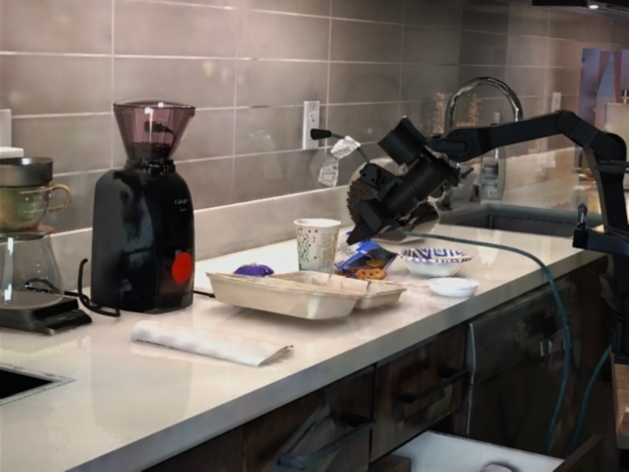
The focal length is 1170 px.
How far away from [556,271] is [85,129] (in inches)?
42.74

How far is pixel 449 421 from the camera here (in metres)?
2.193

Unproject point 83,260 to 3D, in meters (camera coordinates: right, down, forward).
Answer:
(-0.381, 0.041, 1.939)

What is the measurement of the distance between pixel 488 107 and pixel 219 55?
5.077 ft

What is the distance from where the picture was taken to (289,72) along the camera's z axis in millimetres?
2666

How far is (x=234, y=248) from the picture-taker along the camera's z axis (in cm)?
251.6

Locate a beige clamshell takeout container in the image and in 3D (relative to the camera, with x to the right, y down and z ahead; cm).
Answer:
(306, 302), at (-1.2, 10.4, 182.3)

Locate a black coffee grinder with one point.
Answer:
(119,281)

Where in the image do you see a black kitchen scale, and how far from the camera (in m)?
(44, 317), 1.779 m

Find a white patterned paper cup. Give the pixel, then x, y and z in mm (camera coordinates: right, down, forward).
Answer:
(319,240), at (8, 8, 2173)

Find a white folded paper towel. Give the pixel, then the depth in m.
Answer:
[151,331], 1.719 m

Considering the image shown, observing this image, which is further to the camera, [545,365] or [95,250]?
[545,365]

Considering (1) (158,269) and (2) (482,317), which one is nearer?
(1) (158,269)

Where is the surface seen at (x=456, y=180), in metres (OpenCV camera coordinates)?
(0.240, -0.094, 1.984)

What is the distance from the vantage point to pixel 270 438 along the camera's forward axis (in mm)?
1577

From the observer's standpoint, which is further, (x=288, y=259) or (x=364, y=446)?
(x=288, y=259)

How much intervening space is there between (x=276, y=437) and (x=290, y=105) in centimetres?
123.6

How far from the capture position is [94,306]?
6.412ft

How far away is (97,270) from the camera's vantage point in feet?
6.390

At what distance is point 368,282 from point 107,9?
0.676m

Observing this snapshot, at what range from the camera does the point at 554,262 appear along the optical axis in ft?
8.343

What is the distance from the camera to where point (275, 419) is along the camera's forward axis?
158.3 centimetres
